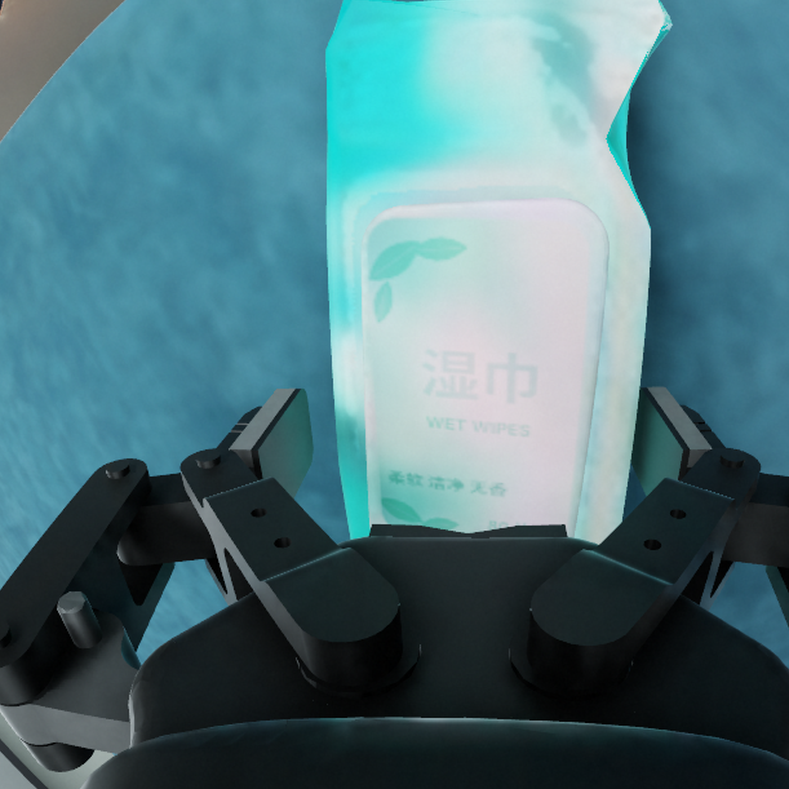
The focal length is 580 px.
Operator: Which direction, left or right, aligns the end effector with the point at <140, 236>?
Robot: Left
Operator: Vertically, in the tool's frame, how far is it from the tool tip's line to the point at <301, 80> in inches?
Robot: 4 inches up
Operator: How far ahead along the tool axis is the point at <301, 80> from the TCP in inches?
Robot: 2 inches
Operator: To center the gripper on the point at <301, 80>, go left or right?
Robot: Left
